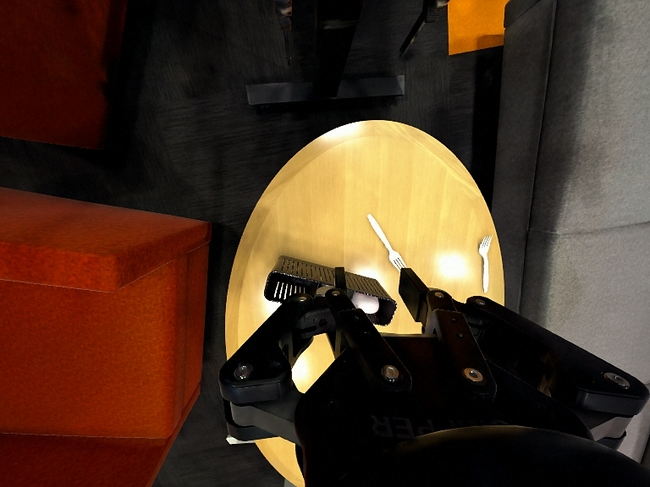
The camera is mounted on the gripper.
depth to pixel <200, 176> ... 957 millimetres
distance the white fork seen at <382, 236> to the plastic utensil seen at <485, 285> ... 314 millimetres
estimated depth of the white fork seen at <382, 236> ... 505 millimetres
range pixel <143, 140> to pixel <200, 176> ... 251 millimetres
